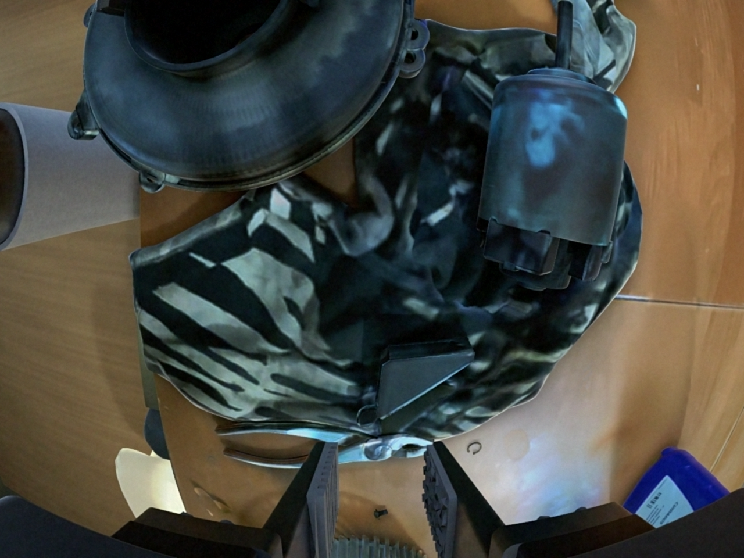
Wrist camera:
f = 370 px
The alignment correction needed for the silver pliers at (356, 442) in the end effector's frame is 1.3 centimeters left and 3.6 centimeters down.
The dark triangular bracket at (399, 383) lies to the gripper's right.
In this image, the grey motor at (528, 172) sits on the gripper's right.
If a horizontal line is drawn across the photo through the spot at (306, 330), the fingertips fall below it.
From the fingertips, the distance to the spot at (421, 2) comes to 24.0 centimeters.
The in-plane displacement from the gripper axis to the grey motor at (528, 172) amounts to 5.9 centimeters right and 10.9 centimeters up.
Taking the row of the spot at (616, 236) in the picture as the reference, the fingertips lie below it.
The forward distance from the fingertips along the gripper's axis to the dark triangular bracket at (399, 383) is 9.1 centimeters.
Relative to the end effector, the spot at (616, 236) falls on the right.
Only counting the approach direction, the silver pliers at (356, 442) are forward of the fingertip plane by 13.2 centimeters.
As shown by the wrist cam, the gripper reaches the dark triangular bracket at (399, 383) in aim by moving up.
